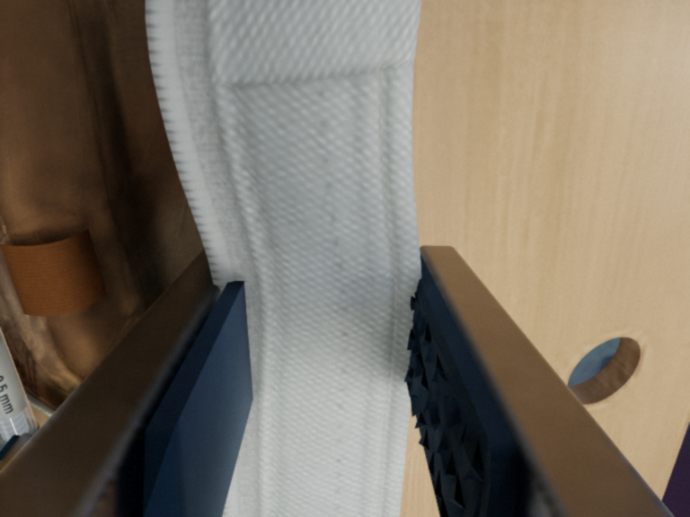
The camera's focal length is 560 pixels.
Of the pair point (557, 351) and point (567, 153), the one farther out is point (557, 351).
Measured in 3D, the distance from point (36, 145) to point (567, 153) is 197 mm.
Along the camera's viewing axis, point (36, 145) is 166 mm out.
The depth of point (36, 305) is 183 mm.
